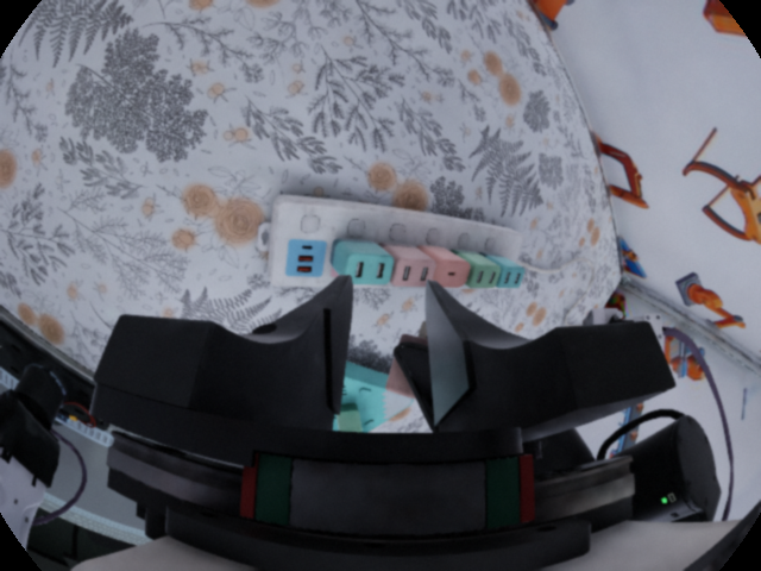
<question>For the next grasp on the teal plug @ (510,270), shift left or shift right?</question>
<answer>right</answer>
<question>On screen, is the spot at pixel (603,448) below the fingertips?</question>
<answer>yes</answer>
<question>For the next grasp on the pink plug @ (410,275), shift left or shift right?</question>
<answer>right</answer>
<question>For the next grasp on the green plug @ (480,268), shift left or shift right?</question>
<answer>right</answer>
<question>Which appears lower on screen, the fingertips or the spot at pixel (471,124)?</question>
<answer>the fingertips</answer>
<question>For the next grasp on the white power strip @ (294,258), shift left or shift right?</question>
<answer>left</answer>
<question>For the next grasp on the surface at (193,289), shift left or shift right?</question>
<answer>left</answer>
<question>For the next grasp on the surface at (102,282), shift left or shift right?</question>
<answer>left</answer>
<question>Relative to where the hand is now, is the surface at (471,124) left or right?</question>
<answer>right</answer>
